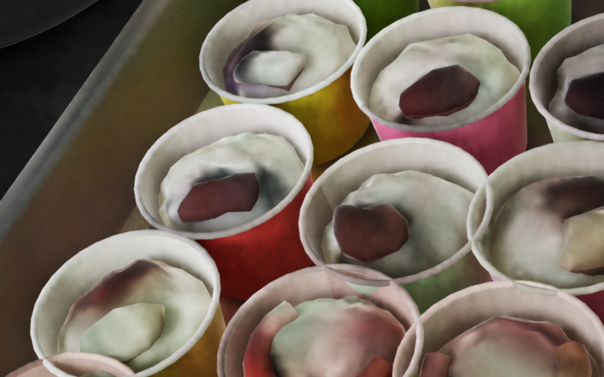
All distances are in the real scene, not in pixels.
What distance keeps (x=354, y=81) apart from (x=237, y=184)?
83 mm

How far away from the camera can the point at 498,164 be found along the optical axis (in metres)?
0.73

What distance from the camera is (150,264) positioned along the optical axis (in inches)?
26.91

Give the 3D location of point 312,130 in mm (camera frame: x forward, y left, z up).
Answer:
(757, -5, 30)

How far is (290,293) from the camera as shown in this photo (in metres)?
0.66

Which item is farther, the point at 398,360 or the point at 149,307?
the point at 149,307

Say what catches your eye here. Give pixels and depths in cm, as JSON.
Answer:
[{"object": "cup", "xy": [85, 363], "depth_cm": 65.0}]

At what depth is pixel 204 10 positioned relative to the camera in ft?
2.70

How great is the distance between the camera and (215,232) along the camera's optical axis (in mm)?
680

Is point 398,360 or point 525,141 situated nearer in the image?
point 398,360

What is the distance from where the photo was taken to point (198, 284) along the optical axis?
0.68 m

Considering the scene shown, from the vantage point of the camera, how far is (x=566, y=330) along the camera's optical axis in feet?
2.03

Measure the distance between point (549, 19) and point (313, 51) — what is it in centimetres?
12.6

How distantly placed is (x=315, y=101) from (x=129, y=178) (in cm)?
10.8

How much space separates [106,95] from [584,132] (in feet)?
0.80

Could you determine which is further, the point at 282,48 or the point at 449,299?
the point at 282,48

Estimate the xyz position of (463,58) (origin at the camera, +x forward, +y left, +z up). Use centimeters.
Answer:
(72.5, -7.9, 6.3)

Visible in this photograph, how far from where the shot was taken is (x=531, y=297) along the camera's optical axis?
0.62 metres
